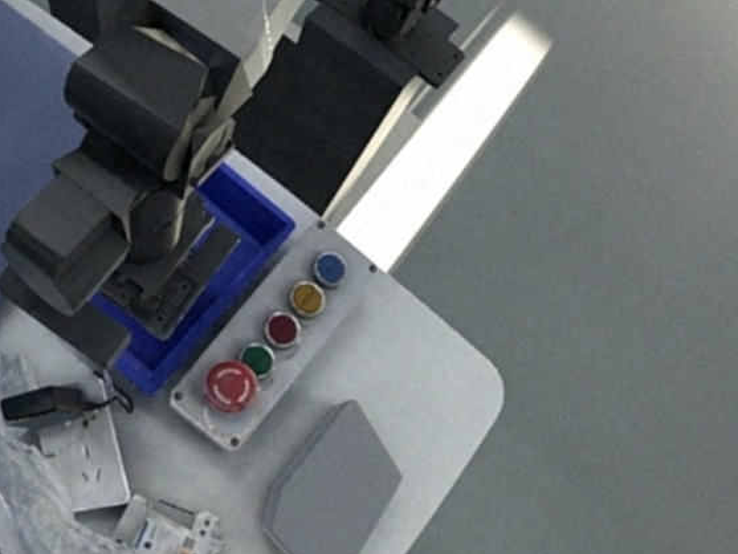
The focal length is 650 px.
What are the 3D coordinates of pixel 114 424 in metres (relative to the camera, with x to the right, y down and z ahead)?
(-0.220, 0.129, 0.524)

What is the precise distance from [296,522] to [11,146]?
1.376ft

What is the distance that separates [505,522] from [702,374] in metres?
0.752

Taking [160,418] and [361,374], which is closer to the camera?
[160,418]

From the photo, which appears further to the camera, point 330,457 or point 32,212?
point 330,457

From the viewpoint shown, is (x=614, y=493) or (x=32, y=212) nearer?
(x=32, y=212)

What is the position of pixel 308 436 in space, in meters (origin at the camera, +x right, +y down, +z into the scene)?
(-0.053, 0.144, 0.572)

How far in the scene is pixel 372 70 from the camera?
2.366 ft

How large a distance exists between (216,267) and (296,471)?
0.177 metres

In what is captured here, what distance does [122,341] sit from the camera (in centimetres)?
37.0

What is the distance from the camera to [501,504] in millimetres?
1374

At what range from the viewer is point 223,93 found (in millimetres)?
288

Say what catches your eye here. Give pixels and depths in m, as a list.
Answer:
- white circuit breaker [164, 537]: 0.465 m
- button box [207, 394]: 0.471 m

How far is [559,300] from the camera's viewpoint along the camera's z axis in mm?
1563

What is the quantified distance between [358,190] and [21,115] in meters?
0.980

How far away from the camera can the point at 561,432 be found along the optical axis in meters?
1.468

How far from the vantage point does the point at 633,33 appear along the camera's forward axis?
196.6cm

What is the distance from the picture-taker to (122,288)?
419mm
